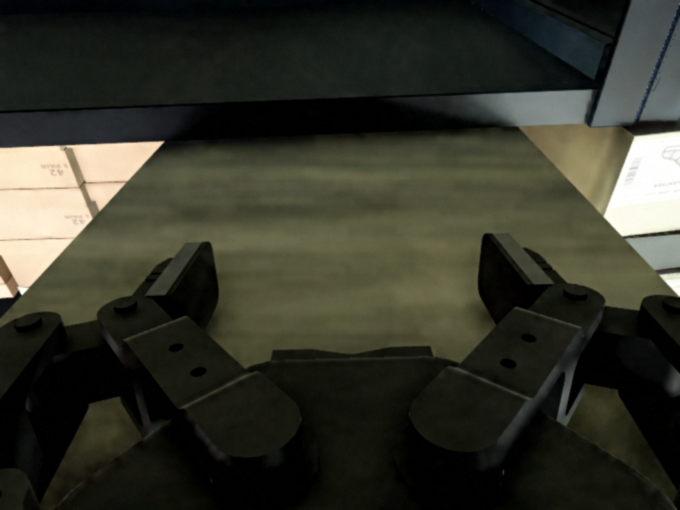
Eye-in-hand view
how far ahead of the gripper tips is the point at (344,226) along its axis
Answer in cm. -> That'd be 4.5 centimetres.
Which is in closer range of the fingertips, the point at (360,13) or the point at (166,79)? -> The point at (166,79) is the closer one.
